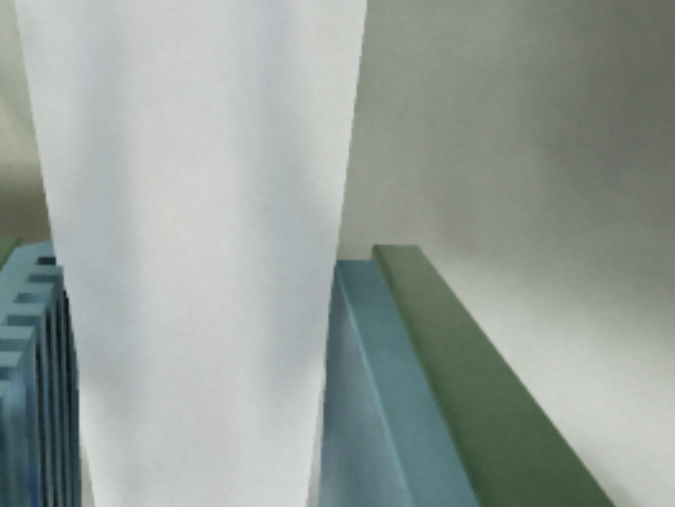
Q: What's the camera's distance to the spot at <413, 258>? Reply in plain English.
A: The camera sees the spot at <413, 258> at a depth of 7.9 cm.
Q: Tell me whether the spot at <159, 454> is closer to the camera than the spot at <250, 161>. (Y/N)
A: N
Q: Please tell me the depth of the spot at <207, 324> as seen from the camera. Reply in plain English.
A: The depth of the spot at <207, 324> is 7.4 cm.
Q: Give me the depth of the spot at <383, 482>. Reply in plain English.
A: From where the picture was taken, the spot at <383, 482> is about 5.4 cm away.
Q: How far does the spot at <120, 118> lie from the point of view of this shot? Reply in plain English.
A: The distance between the lens and the spot at <120, 118> is 6.2 cm.
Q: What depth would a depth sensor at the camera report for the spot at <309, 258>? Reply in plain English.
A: The distance from the camera to the spot at <309, 258> is 7.3 cm.
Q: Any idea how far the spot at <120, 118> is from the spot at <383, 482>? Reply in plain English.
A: The segment joining the spot at <120, 118> and the spot at <383, 482> has a length of 2.5 cm.
